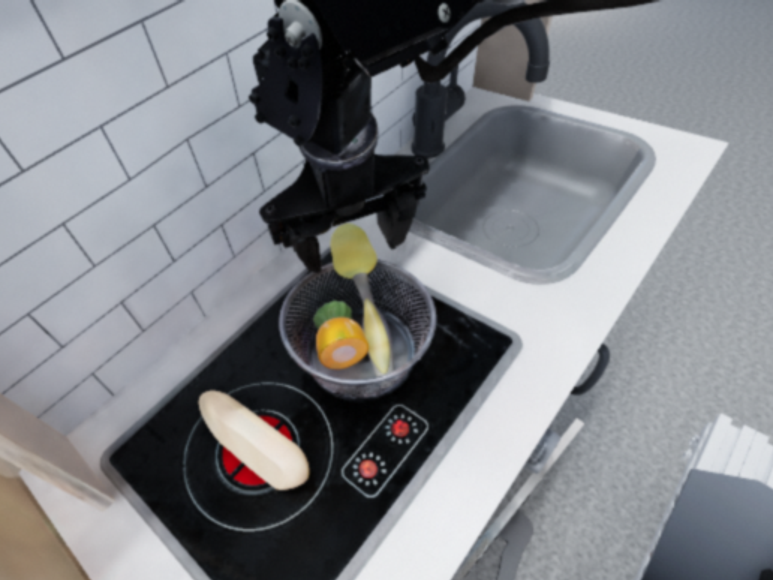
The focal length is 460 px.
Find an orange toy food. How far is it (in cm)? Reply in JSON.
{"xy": [340, 330], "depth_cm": 33.2}
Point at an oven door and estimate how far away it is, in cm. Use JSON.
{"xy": [511, 529], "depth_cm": 41.5}
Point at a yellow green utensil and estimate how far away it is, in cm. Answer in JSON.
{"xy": [354, 254], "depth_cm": 33.5}
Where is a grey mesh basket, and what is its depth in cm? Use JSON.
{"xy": [363, 373], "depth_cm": 35.0}
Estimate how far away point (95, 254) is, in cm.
30.2
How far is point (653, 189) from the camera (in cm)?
43.6
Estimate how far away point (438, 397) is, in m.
0.333
